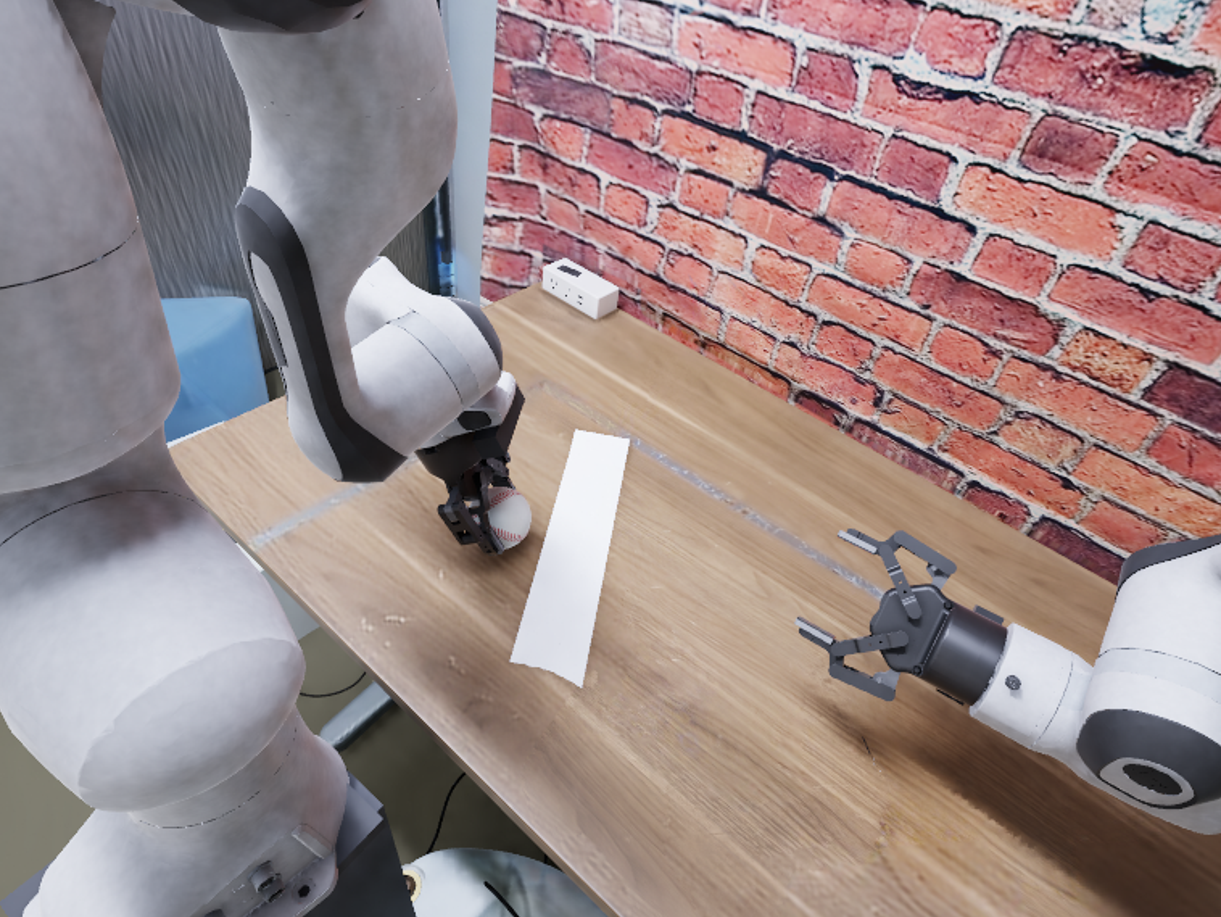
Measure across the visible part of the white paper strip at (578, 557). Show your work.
Physical size ≈ 8.0 cm
Edges: (541, 550), (605, 563)
Apparent size = sqrt((605 - 541)^2 + (563 - 550)^2) = 65 px
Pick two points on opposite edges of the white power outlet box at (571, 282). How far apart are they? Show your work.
Physical size ≈ 15.3 cm
Edges: (544, 266), (616, 309)
Apparent size = sqrt((616 - 544)^2 + (309 - 266)^2) = 84 px
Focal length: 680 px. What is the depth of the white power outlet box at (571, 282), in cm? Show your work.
Depth = focal length * physical size / apparent size = 680 * 15.3 / 84 = 123.9 cm
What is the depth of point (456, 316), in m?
0.56
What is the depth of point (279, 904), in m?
0.52
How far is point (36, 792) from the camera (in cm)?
129.5
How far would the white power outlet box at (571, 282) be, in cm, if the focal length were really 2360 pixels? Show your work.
Depth = focal length * physical size / apparent size = 2360 * 15.3 / 84 = 429.9 cm
